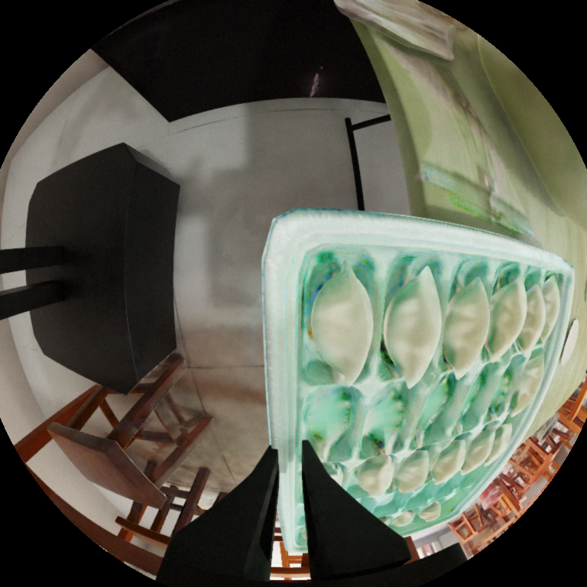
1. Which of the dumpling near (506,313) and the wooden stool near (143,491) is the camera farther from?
The wooden stool.
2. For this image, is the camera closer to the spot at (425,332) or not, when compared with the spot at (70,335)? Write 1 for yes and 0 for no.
1
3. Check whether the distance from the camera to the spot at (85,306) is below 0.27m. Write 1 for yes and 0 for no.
0
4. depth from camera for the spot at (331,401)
0.110m.
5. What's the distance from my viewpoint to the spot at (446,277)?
0.085m.
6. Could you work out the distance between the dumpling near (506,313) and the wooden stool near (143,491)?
0.632m.
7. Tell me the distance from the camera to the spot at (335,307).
0.082m.
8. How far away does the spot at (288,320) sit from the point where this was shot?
0.076m.
